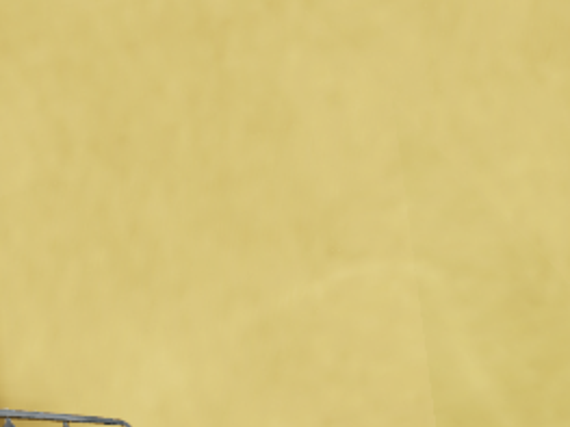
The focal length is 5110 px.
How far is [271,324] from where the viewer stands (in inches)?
48.60

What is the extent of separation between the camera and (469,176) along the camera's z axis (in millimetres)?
1239

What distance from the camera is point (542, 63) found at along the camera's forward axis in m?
1.244

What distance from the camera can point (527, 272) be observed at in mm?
1233

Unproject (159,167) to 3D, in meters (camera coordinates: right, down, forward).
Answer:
(-0.031, -0.011, 1.244)

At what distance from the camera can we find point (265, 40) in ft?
4.101

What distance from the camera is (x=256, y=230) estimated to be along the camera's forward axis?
1.240 metres

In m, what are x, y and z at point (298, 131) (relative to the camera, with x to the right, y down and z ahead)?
(0.003, -0.020, 1.244)

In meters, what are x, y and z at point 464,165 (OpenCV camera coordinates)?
(0.044, -0.012, 1.240)

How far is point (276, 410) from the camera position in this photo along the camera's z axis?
1.230 metres

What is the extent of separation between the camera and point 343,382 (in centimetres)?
123.0

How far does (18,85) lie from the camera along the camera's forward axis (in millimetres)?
1251
